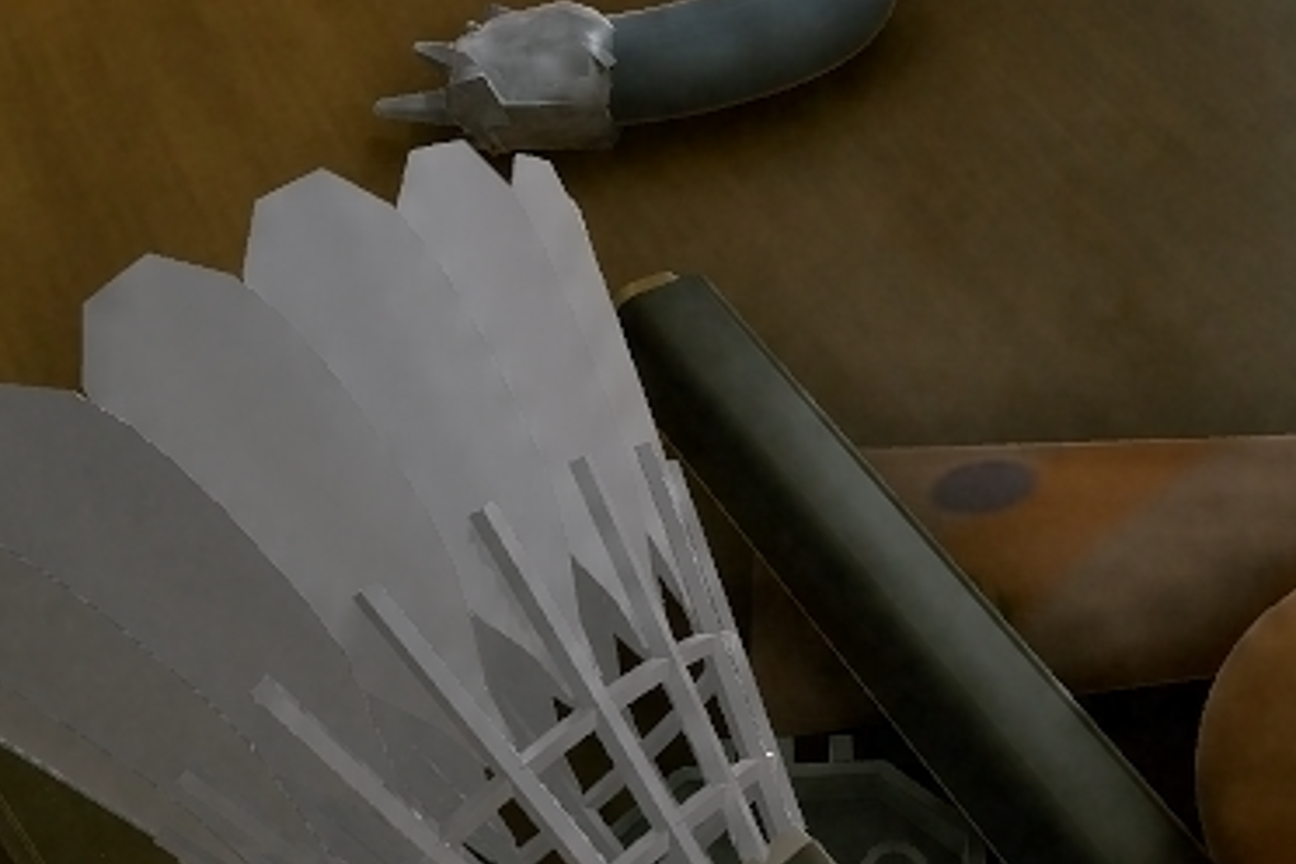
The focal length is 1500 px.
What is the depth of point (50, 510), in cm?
9.5
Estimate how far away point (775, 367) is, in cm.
15.3
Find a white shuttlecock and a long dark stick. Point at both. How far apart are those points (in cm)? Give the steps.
White shuttlecock: at (395, 607), depth ≈ 9.7 cm
Long dark stick: at (702, 374), depth ≈ 15.0 cm
Offset across the image ≈ 2.1 cm
Depth offset = 15.0 − 9.7 = 5.3 cm
Total distance = √(offset across the image² + depth offset²) = √(2.1² + 5.3²) = 5.7 cm
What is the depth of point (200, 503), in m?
0.095
